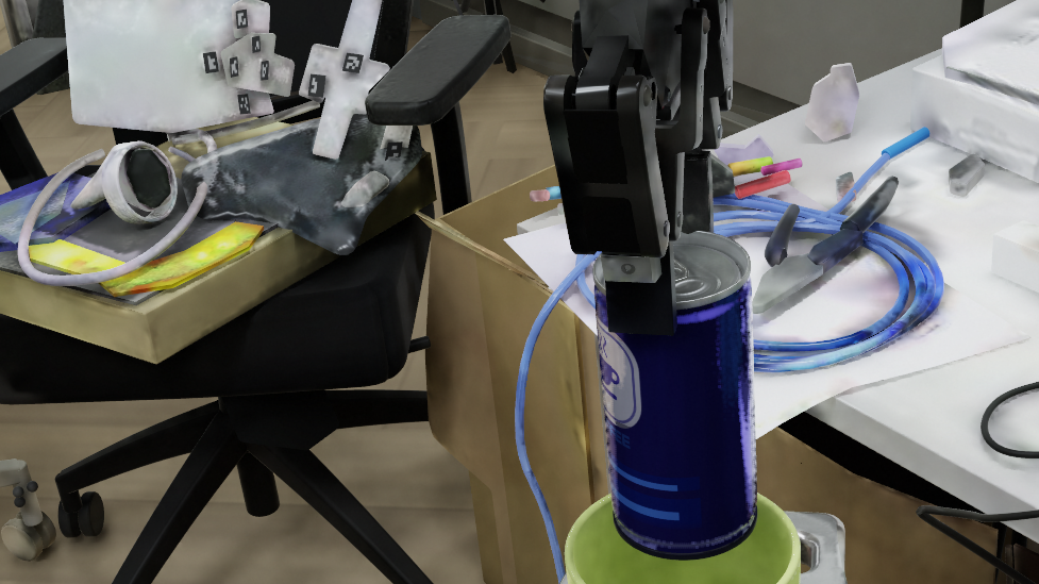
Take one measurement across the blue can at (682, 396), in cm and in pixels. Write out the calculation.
Actual size ≈ 5.1 cm
Edge pixels: (603, 402), (753, 391)
Size in pixels = sqrt((753 - 603)^2 + (402 - 391)^2) = 150 px
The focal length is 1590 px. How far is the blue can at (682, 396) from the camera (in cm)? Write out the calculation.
Distance = focal length * actual size / size in pixels = 1590 * 5.1 / 150 = 54.1 cm
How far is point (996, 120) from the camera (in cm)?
114.3
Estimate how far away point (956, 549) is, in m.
1.202
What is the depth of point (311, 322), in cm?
166.8
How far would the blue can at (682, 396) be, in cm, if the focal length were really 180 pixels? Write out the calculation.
Distance = focal length * actual size / size in pixels = 180 * 5.1 / 150 = 6.1 cm
